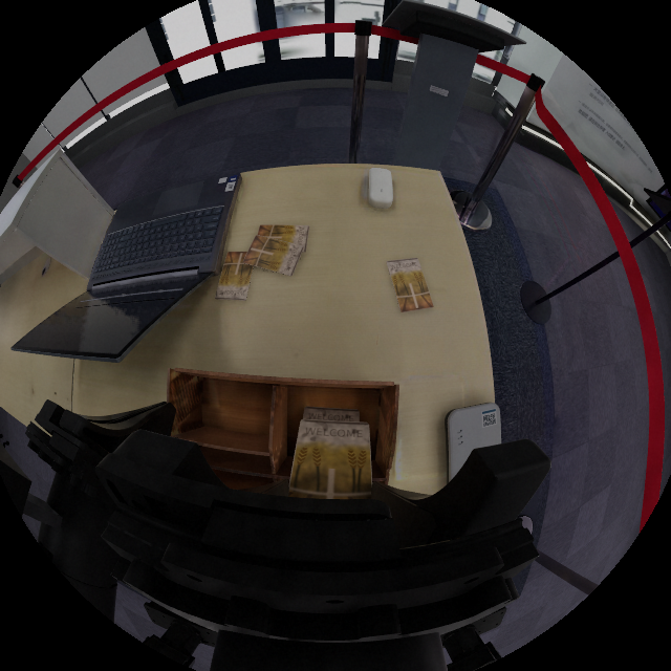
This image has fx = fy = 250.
(1) Left or right: which way must the jaws travel to line up with the card seen at 283,251?
Solution: left
(2) What planar move lines the claw up with the dark gray laptop seen at 125,298, no forward motion? A rough figure will do. Don't use digits.
Solution: thirty-one centimetres left and ten centimetres up
(3) how far do my fingers have to go to hit the welcome card seen at 415,288, each way
A rough figure will do. Don't use digits.
Solution: twelve centimetres right, ten centimetres up and twenty-five centimetres forward
(4) What's the remaining forward stroke to the card seen at 283,251? A rough figure will do. Don't use digits.
Solution: twenty-eight centimetres
(5) up or down in the picture so the gripper points at the card seen at 283,251
Solution: up
(6) fingertips to the dark gray laptop seen at 125,298, forward component along the tool axis only? A rough figure will do. Don't use digits.
Solution: eighteen centimetres
